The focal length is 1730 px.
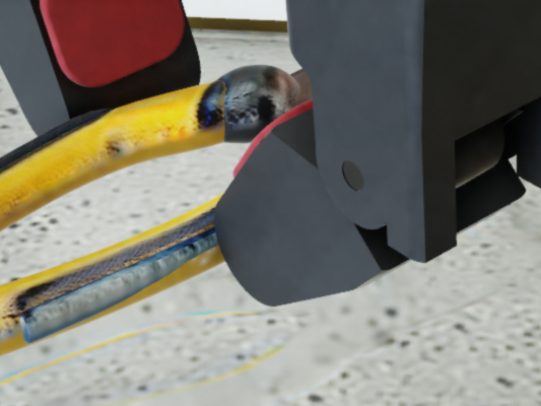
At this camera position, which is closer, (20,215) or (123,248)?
(123,248)

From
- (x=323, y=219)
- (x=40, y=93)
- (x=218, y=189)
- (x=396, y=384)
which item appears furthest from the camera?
(x=218, y=189)

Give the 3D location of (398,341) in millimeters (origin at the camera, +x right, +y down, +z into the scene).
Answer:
(35, 38, 477)

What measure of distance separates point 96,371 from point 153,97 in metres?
0.100

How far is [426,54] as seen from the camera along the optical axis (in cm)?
28.3

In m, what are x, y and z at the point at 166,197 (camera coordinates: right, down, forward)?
(-0.032, -0.002, 0.533)

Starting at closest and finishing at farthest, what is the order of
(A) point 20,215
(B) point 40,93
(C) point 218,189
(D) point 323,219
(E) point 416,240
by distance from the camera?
(E) point 416,240
(D) point 323,219
(A) point 20,215
(B) point 40,93
(C) point 218,189

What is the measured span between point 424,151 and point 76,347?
20.9cm

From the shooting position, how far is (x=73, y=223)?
525 mm

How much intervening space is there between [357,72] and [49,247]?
23.7 cm

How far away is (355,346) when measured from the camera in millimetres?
476

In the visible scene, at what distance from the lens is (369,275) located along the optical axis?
323 mm

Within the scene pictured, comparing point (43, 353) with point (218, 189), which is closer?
point (43, 353)

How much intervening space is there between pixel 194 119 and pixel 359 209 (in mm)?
96

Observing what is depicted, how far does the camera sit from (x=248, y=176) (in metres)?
0.345

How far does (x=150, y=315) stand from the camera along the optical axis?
49.0 centimetres

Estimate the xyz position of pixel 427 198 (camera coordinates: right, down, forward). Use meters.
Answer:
(0.027, -0.001, 0.299)

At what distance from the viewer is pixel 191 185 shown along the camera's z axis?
53.8 cm

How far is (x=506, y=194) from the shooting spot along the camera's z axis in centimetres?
33.6

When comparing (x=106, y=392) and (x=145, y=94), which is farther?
(x=106, y=392)

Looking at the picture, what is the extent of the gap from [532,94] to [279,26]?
30.5 cm

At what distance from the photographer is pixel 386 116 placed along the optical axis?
29.5 centimetres

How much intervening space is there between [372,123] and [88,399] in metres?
0.189
